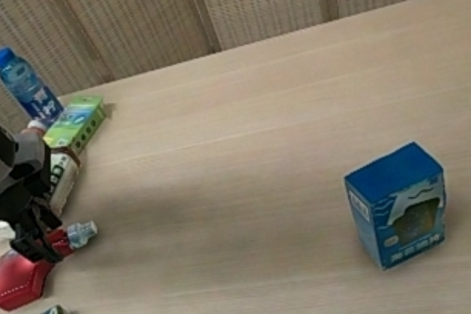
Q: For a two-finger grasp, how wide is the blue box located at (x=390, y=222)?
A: approximately 11.2 cm
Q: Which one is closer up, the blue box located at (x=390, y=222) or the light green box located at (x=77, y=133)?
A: the blue box
